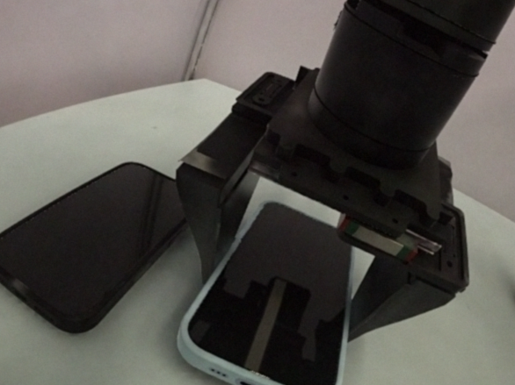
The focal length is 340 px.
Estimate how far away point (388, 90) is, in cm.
10.6
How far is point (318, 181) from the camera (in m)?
0.121
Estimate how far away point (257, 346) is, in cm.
14.1
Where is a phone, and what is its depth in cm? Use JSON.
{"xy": [277, 277], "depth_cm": 18.5}
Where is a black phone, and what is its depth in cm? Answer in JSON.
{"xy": [136, 224], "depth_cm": 19.6}
